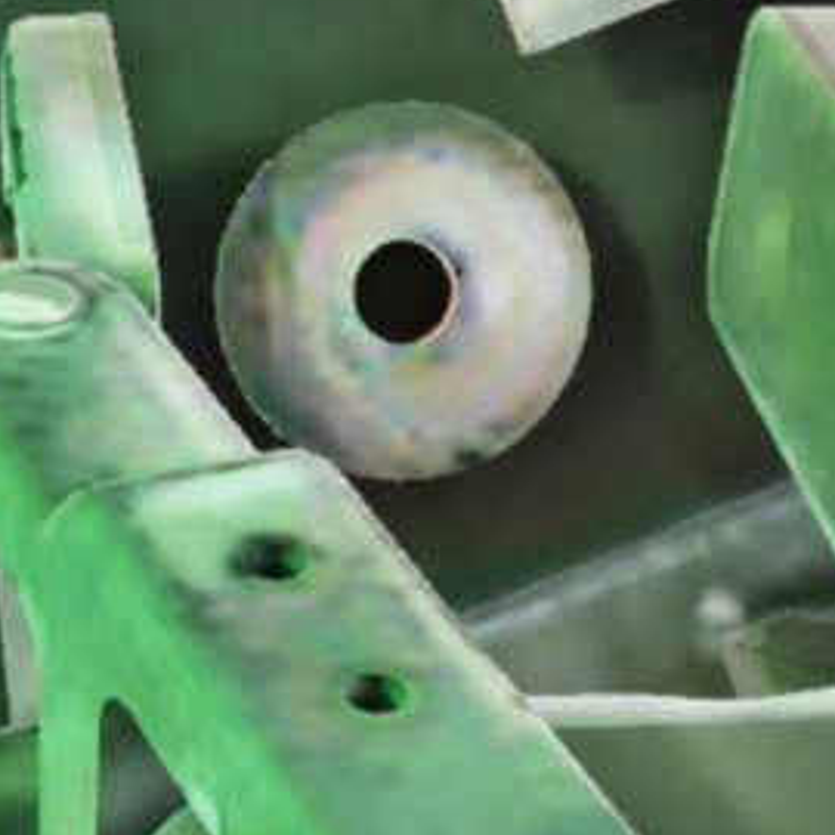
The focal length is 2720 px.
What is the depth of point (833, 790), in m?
0.10
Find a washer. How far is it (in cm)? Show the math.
Location: (511, 276)
Edge pixels: (269, 425), (537, 156)
Size in the image = sqrt((537 - 269)**2 + (425 - 156)**2) = 380 px
Physical size ~ 2.5 cm
Distance = focal length * physical size / size in the image = 2720 * 2.5 / 380 = 17.9 cm
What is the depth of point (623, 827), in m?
0.09
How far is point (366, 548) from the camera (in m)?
0.10
